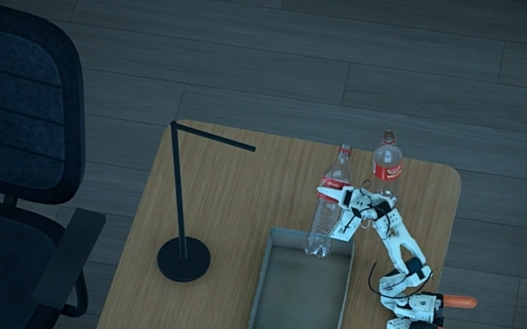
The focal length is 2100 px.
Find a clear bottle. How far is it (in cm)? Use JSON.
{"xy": [384, 173], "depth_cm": 461.1}
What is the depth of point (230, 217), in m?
4.73
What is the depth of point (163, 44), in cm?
604.8
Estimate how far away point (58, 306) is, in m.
4.66
